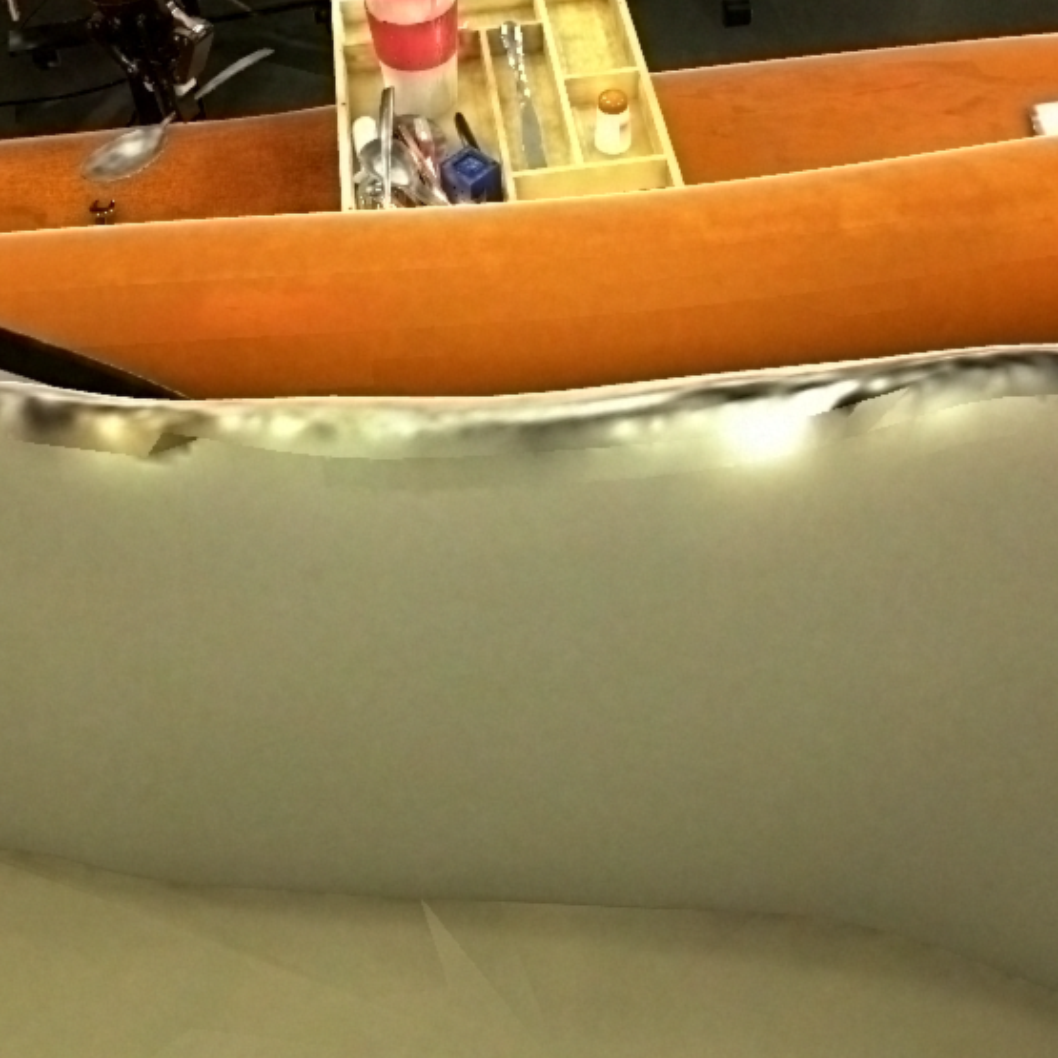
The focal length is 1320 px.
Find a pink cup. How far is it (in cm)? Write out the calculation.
Location: (424, 58)
Endpoints: (376, 51), (457, 47)
Span in pixels = sqrt((457 - 376)**2 + (51 - 47)**2) = 81 px
Physical span ~ 7.7 cm
Distance from the camera = focal length * physical span / span in pixels = 1320 * 7.7 / 81 = 125.5 cm
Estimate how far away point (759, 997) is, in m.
0.647
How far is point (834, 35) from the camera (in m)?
2.404
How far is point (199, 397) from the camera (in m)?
0.706
